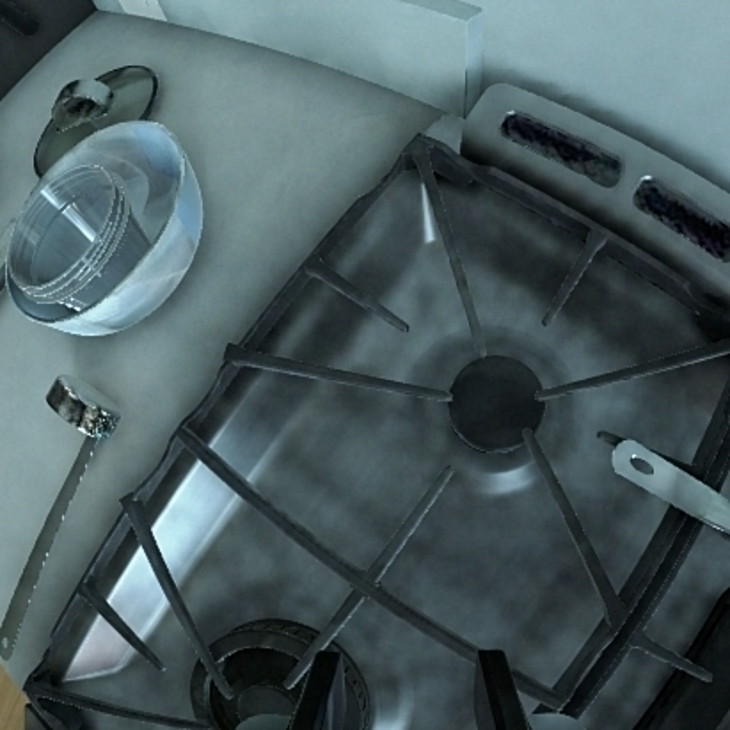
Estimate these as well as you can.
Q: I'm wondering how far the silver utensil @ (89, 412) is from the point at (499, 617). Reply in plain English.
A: A string stretched from the point at (499, 617) to the silver utensil @ (89, 412) would measure 301 mm.
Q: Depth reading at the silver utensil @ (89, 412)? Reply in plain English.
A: The silver utensil @ (89, 412) sits 283 mm from the camera.
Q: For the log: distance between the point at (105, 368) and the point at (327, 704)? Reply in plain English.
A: The distance separating the point at (105, 368) and the point at (327, 704) is roughly 330 mm.
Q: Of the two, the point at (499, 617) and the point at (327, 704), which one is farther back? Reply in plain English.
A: Of the point at (499, 617) and the point at (327, 704), the one with the larger depth is the point at (499, 617).
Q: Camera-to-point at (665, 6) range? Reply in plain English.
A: The camera depth at the point at (665, 6) is 177 mm.
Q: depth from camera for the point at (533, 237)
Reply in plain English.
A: Seen from the camera, the point at (533, 237) lies at a depth of 306 mm.
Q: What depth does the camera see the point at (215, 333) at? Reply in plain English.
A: Seen from the camera, the point at (215, 333) lies at a depth of 335 mm.
